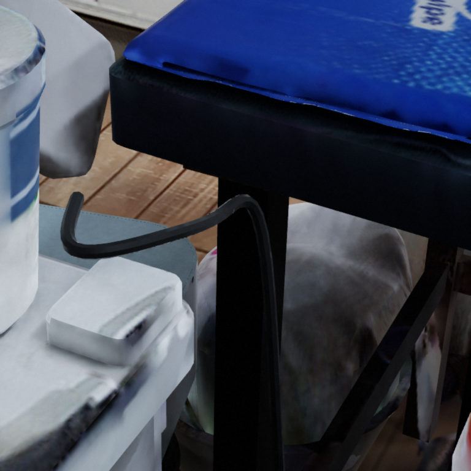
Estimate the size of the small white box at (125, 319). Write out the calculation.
Actual size ≈ 4.1 cm
Endpoints: (79, 279), (151, 342)
Size in the image = √((151 − 79)² + (342 − 279)²) = 96 px
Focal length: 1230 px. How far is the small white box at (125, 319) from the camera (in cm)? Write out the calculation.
Distance = focal length × actual size / size in the image = 1230 × 4.1 / 96 = 52.5 cm
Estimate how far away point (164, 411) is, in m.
0.56
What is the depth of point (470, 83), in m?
0.67
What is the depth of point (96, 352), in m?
0.48
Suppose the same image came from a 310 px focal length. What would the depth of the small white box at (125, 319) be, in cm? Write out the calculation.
Distance = focal length × actual size / size in the image = 310 × 4.1 / 96 = 13.2 cm
